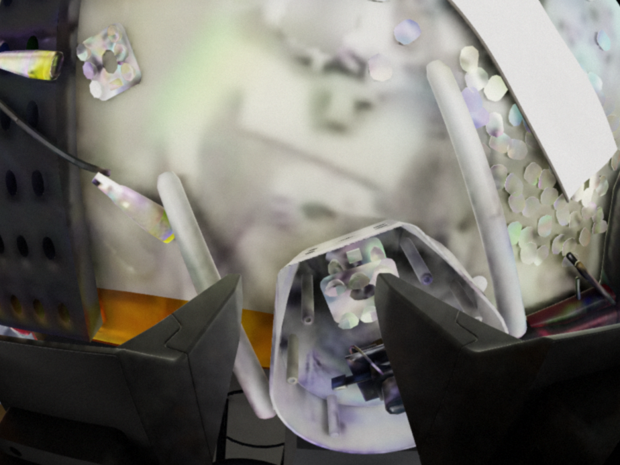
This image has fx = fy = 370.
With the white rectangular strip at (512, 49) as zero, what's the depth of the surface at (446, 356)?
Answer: -3.1in
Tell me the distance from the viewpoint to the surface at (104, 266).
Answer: 7.9in
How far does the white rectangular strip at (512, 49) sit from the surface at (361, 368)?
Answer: 7.2in
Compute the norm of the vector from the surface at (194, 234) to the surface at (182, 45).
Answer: 3.7in
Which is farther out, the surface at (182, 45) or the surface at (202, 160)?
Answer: the surface at (202, 160)
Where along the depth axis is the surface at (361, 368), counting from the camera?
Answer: 7.1in
